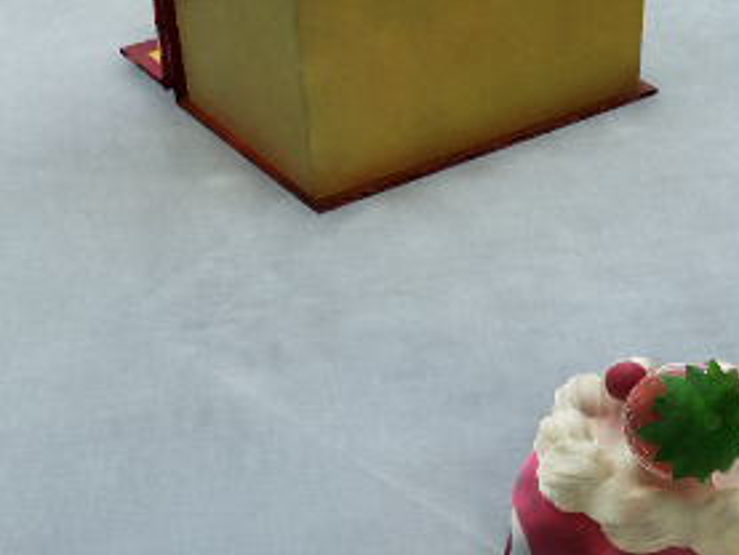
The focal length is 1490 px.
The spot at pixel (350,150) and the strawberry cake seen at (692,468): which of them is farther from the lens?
the spot at pixel (350,150)

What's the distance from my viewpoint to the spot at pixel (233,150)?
50.8 cm

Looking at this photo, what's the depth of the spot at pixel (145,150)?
51.1 cm

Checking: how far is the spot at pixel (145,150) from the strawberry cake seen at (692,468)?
28.8 cm

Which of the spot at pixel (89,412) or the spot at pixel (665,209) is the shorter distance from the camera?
the spot at pixel (89,412)

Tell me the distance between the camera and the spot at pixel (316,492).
35.5 cm

